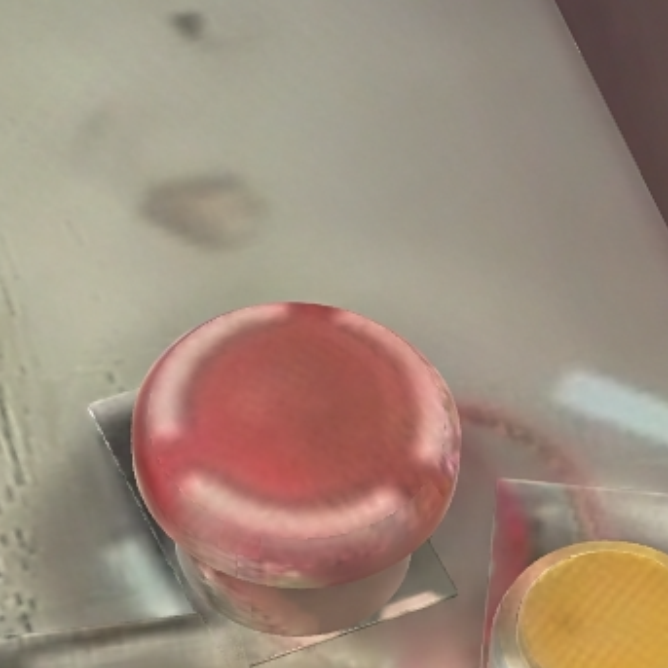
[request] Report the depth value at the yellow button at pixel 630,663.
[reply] The yellow button at pixel 630,663 sits about 18.6 inches away.
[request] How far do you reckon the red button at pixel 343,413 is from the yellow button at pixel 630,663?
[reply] 1.8 inches
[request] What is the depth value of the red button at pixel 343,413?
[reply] 18.6 inches or so.
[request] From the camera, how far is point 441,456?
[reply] I'd estimate 18.6 inches.
